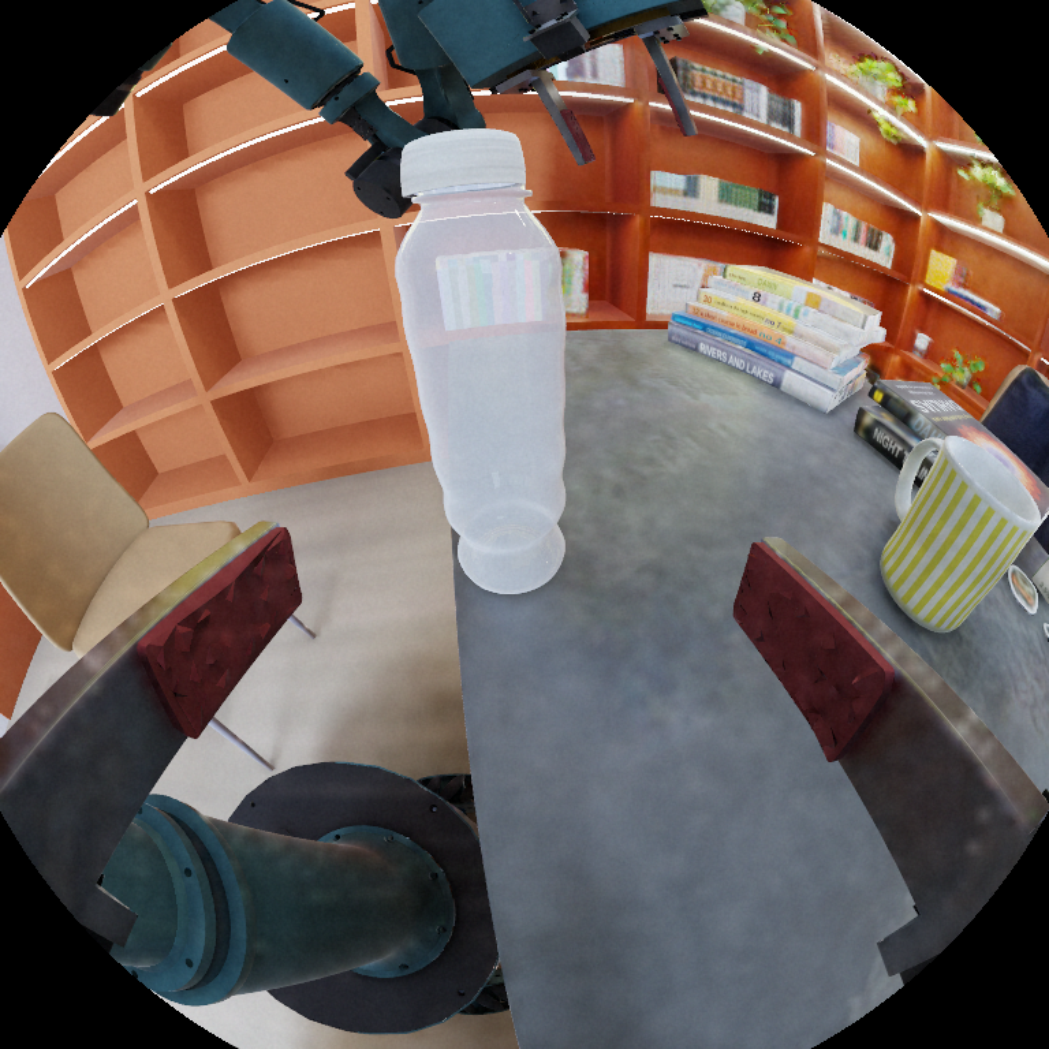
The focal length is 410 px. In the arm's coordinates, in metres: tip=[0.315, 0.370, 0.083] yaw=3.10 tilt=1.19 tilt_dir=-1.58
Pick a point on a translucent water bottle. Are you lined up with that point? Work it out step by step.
Translucent water bottle: pixel (495, 355)
Where the gripper would land if lowered vertically: (533, 748)
Error right in the picture ≈ -0.009 m
Error up in the picture ≈ 0.076 m
Picture right, in the arm's axes = (cos(yaw), sin(yaw)) = (cos(3.10), sin(3.10)) = (-0.999, 0.042)
Picture up, in the arm's axes = (-sin(yaw), cos(yaw)) = (-0.042, -0.999)
Move = error right × picture right + error up × picture up = -0.009 × (-0.999, 0.042) + 0.076 × (-0.042, -0.999) = (0.006, -0.076) m
Target = tip + move = (0.315, 0.370) + (0.006, -0.076) = (0.321, 0.294) m
Length of the move = √(0.006² + (-0.076)²) = 0.076 m
Lined up (within 0.02 m)? 0.076 ≥ 0.02, so no
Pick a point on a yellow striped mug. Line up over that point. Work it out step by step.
Yellow striped mug: pixel (939, 552)
Where the gripper would land if lowered vertically: (533, 748)
Error right in the picture ≈ 0.221 m
Error up in the picture ≈ 0.051 m
Picture right, in the arm's axes = (cos(yaw), sin(yaw)) = (cos(3.10), sin(3.10)) = (-0.999, 0.042)
Picture up, in the arm's axes = (-sin(yaw), cos(yaw)) = (-0.042, -0.999)
Move = error right × picture right + error up × picture up = 0.221 × (-0.999, 0.042) + 0.051 × (-0.042, -0.999) = (-0.223, -0.042) m
Target = tip + move = (0.315, 0.370) + (-0.223, -0.042) = (0.092, 0.328) m
Length of the move = √((-0.223)² + (-0.042)²) = 0.227 m
Lined up before moving (within 0.02 m)? 0.227 ≥ 0.02, so no
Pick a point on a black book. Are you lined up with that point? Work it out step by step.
Black book: pixel (881, 439)
Where the gripper would land if lowered vertically: (533, 748)
Error right in the picture ≈ 0.334 m
Error up in the picture ≈ 0.224 m
Picture right, in the arm's axes = (cos(yaw), sin(yaw)) = (cos(3.10), sin(3.10)) = (-0.999, 0.042)
Picture up, in the arm's axes = (-sin(yaw), cos(yaw)) = (-0.042, -0.999)
Move = error right × picture right + error up × picture up = 0.334 × (-0.999, 0.042) + 0.224 × (-0.042, -0.999) = (-0.343, -0.210) m
Target = tip + move = (0.315, 0.370) + (-0.343, -0.210) = (-0.028, 0.160) m
Length of the move = √((-0.343)² + (-0.210)²) = 0.402 m
Lined up (within 0.02 m)? 0.402 ≥ 0.02, so no
